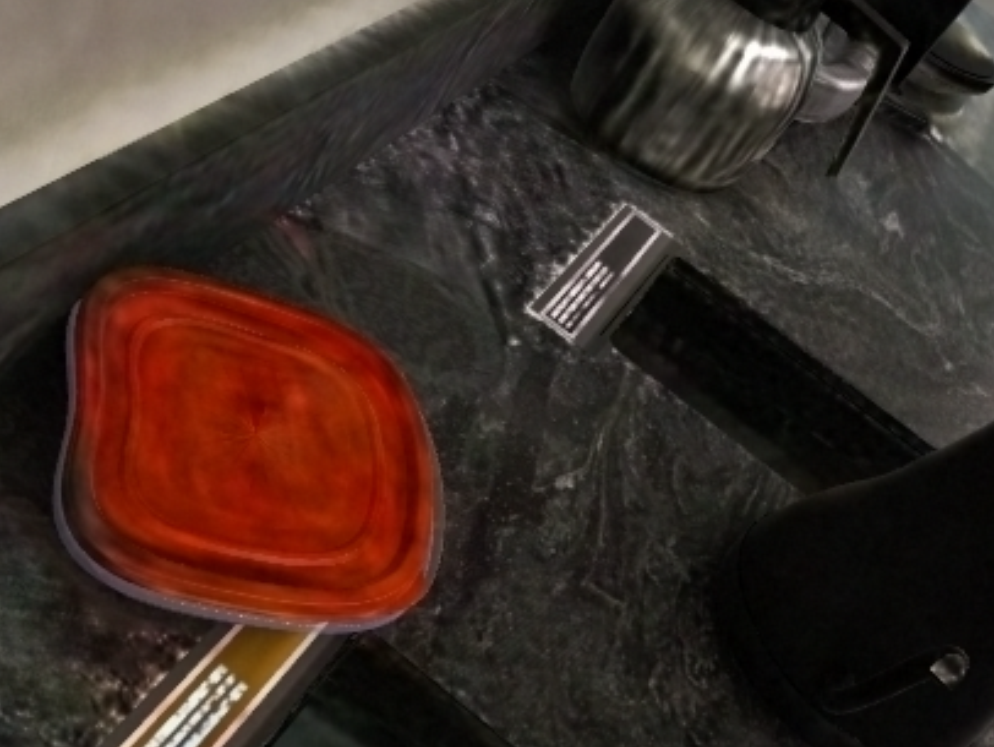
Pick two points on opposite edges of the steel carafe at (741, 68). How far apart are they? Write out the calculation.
True size ≈ 20.2 cm
Opposite edges: (612, 4), (863, 130)
Apparent size = √((863 − 612)² + (130 − 4)²) = 281 px
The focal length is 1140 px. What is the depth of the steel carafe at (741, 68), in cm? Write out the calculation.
Depth = focal length × true size / apparent size = 1140 × 20.2 / 281 = 82.0 cm
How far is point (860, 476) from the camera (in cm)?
88.2
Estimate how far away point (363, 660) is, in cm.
52.0
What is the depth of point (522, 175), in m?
0.794
